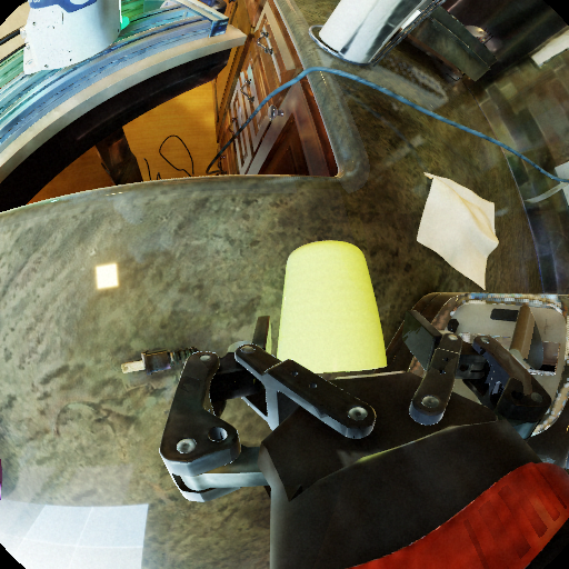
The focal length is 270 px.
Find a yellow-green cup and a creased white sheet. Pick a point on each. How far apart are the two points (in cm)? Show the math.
Yellow-green cup: pixel (331, 337), depth: about 14.5 cm
Creased white sheet: pixel (442, 231), depth: about 28.7 cm
Offset across the image: about 19.7 cm
Depth offset = 28.7 - 14.5 = 14.2 cm
Total distance = sqrt(offset across the image^2 + depth offset^2) = sqrt(19.7^2 + 14.2^2) = 24.3 cm
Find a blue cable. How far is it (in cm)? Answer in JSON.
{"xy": [498, 142], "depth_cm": 29.6}
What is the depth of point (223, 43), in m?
0.346
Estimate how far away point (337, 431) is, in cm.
7.1
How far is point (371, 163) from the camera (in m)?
0.272
